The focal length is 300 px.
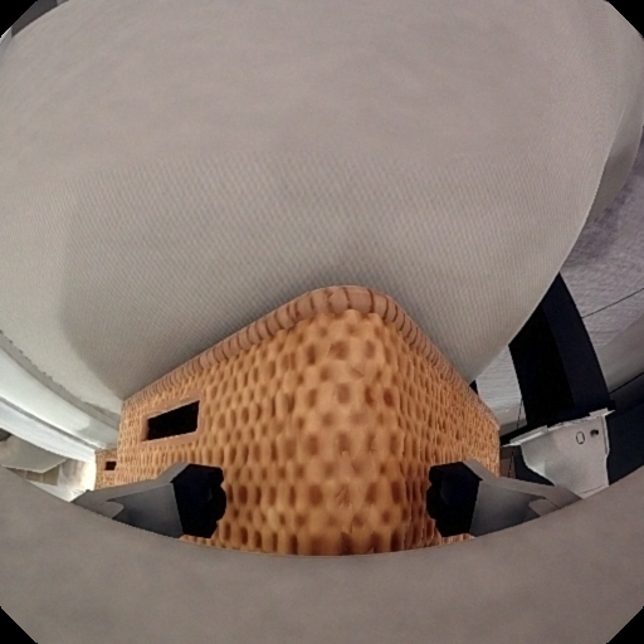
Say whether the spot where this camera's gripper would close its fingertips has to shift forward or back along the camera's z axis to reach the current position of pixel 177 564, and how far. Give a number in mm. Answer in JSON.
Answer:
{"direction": "back", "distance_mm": 55}

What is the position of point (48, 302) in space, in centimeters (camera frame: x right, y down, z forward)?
(-17.7, -1.3, 13.4)

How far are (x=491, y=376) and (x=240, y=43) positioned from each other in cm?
164.6

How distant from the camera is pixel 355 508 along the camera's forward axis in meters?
0.074

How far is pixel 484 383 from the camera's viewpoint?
57.26 inches

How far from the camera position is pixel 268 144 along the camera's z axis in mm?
111

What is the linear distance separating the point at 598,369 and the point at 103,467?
1.020 metres

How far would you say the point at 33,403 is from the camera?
0.777ft

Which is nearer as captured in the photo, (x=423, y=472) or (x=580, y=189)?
(x=423, y=472)

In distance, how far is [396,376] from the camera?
0.105 m

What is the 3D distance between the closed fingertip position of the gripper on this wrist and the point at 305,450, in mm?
14

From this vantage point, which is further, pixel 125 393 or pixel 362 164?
pixel 125 393

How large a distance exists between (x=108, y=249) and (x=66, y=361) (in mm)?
142

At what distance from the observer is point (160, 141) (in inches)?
4.16

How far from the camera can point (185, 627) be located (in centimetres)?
1.6

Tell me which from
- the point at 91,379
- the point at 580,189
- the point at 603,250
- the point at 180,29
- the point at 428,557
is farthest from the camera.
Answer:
the point at 603,250

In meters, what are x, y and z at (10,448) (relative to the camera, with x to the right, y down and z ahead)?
(-1.585, 0.644, 0.798)

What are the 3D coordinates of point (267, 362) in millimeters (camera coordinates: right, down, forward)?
(-22, 16, 115)

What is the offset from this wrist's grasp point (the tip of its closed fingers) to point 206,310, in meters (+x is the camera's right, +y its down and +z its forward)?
(-0.060, -0.058, 0.062)

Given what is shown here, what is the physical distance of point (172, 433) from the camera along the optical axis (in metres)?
0.285

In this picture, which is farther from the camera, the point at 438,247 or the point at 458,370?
the point at 458,370

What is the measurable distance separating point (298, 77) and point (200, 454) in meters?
0.184

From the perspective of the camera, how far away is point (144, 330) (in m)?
0.151

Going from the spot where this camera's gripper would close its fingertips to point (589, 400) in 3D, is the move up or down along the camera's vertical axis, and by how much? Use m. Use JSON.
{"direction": "down", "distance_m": 0.095}

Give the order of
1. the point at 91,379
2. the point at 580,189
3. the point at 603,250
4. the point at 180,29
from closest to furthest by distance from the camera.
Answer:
the point at 180,29
the point at 580,189
the point at 91,379
the point at 603,250

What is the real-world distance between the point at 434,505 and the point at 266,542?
5.7cm
